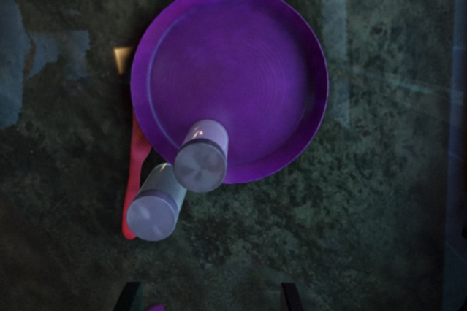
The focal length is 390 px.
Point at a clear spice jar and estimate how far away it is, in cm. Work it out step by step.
Position in the image: (203, 127)
Edges: (188, 131), (228, 142)
Apparent size = √((228 - 188)² + (142 - 131)²) = 41 px
Physical size ≈ 3.8 cm
Distance = focal length × physical size / apparent size = 390 × 3.8 / 41 = 36.1 cm
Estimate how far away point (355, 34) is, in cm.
36.6
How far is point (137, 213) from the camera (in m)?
0.328
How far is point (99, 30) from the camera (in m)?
0.373
